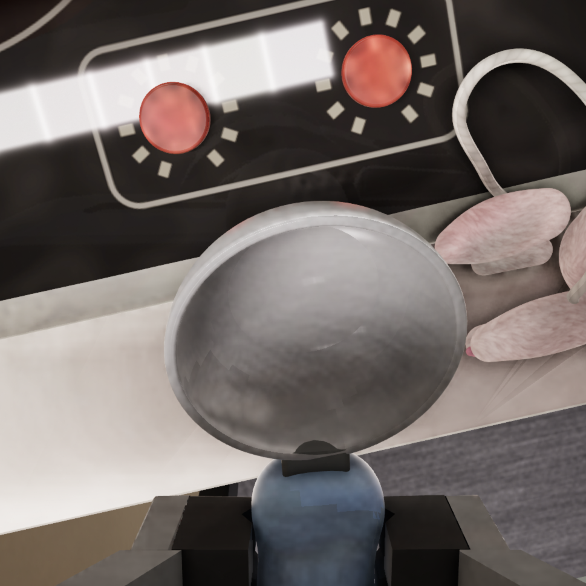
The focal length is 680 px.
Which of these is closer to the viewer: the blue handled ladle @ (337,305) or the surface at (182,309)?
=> the surface at (182,309)
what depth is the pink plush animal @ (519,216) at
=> approx. 12.2 centimetres
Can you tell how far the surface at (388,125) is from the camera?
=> approx. 12.3 centimetres
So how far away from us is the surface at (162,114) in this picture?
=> approx. 11.9 centimetres
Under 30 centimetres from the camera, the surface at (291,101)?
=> yes
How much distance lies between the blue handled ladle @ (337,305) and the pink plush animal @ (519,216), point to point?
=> approx. 4.7 centimetres
